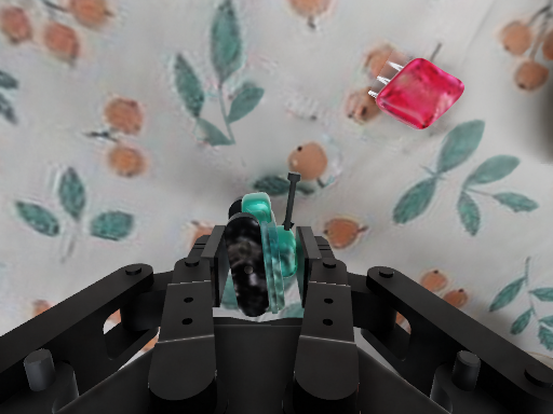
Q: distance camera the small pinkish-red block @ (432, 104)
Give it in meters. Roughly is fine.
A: 0.20 meters
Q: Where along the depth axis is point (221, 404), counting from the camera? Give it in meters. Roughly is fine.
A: 0.06 meters
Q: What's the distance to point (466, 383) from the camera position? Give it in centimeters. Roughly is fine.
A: 8 centimeters
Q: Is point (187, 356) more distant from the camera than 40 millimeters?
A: yes
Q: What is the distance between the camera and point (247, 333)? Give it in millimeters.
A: 83 millimeters
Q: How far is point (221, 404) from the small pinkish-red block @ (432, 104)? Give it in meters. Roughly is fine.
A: 0.19 meters
